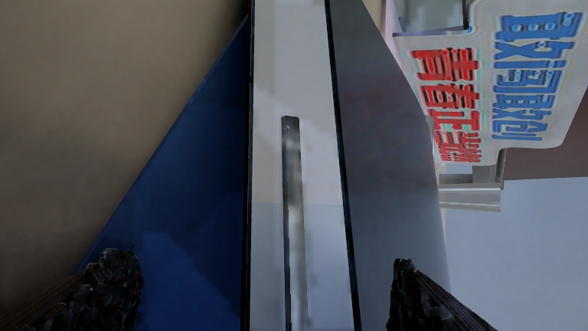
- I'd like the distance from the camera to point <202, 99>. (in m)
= 0.133
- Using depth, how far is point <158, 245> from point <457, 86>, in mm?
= 463
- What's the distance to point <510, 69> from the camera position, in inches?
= 17.0
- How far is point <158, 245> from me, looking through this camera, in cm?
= 11.4
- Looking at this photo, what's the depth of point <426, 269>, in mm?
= 197
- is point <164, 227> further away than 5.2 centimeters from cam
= Yes
